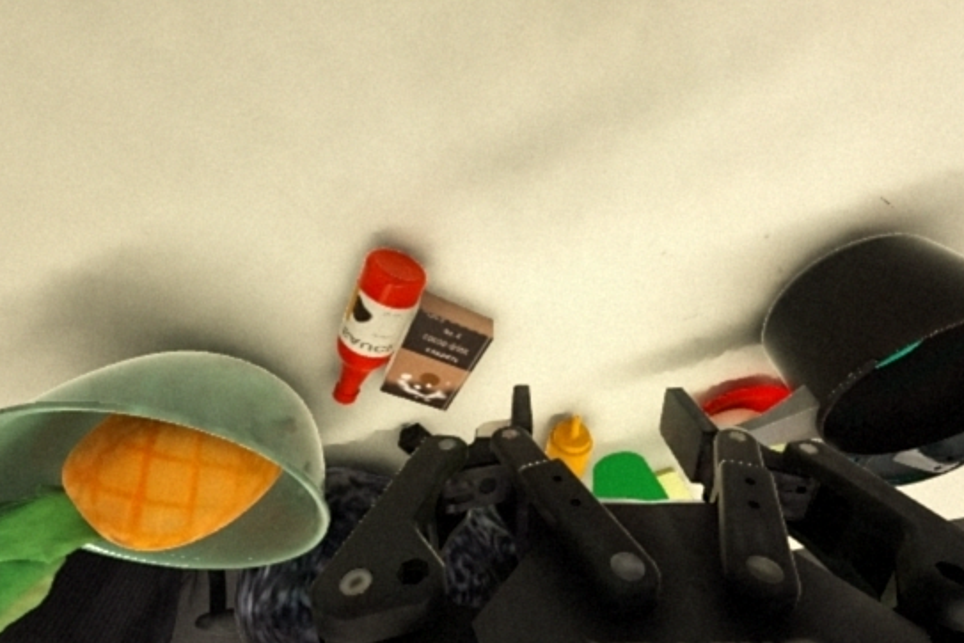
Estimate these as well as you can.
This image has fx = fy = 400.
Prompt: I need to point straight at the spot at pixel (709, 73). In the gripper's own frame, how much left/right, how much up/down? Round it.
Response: right 0.05 metres; up 0.13 metres

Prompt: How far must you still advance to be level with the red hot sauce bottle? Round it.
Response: 0.06 metres

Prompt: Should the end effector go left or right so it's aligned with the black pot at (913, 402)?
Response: right

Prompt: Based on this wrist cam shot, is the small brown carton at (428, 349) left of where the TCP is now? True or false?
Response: true

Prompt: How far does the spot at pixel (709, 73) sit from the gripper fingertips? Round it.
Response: 0.15 metres

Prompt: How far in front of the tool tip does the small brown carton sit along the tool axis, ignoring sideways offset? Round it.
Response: 0.08 metres

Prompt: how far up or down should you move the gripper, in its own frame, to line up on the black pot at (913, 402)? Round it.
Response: down 0.04 metres

